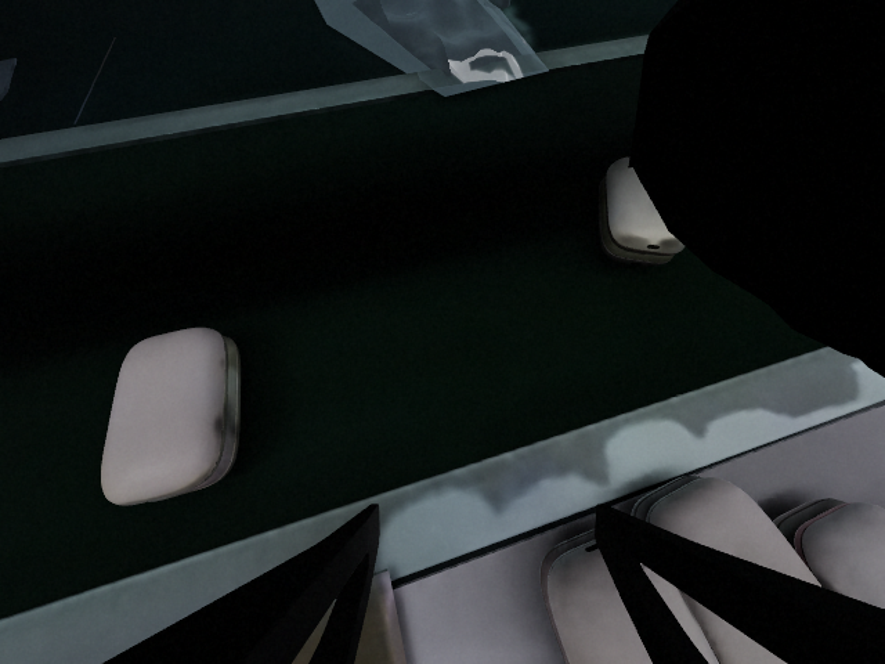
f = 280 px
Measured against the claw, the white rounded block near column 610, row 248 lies right.
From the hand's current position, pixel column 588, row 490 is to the right.
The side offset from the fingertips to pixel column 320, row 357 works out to 10.5 cm left.
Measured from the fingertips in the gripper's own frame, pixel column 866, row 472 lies 23.8 cm right, 2.0 cm down and 6.4 cm forward.
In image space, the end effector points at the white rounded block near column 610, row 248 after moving up.
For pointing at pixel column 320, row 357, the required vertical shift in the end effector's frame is up.
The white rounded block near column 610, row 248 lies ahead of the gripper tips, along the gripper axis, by 12.7 cm.
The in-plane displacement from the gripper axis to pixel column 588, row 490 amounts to 6.9 cm right and 2.9 cm down.
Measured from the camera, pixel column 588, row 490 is 16.4 cm away.
